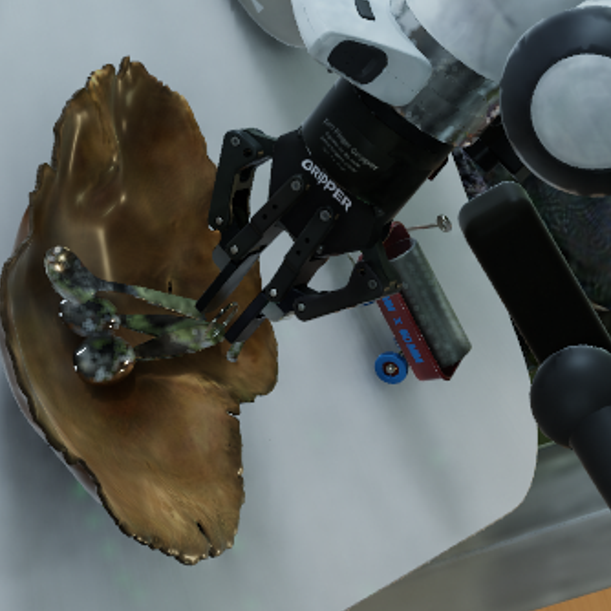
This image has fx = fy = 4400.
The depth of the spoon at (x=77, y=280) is 2.47 m.
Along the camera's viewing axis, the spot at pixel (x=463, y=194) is 2.97 m out.
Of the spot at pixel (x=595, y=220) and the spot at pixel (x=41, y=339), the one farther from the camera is the spot at pixel (x=595, y=220).
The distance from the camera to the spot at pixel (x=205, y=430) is 2.50 m.
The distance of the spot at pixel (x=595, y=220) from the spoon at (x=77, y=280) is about 0.90 m.
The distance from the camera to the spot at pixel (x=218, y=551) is 2.45 m.
